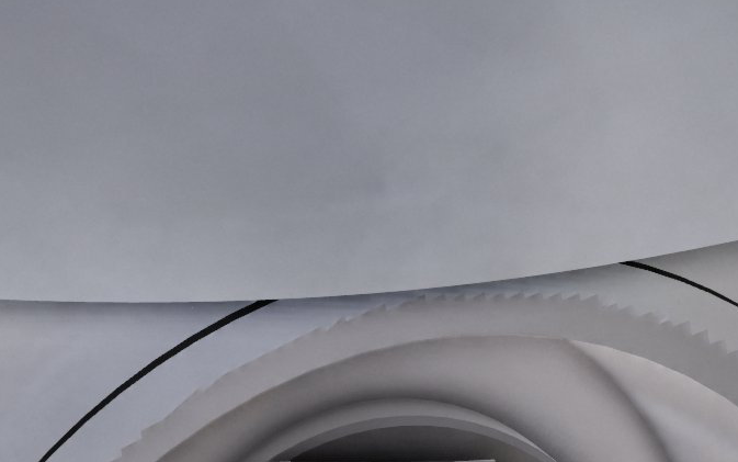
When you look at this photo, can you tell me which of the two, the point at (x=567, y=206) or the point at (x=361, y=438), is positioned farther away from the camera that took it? The farther one is the point at (x=361, y=438).
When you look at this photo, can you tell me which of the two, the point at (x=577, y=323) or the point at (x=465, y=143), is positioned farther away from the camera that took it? The farther one is the point at (x=577, y=323).
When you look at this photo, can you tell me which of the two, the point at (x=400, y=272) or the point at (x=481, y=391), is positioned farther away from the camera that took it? The farther one is the point at (x=481, y=391).
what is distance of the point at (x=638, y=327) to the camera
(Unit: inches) 2.8 inches.
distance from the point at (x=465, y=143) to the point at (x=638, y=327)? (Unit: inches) Estimated: 1.9 inches.
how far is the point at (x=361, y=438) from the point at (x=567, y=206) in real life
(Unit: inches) Straight line: 2.3 inches.
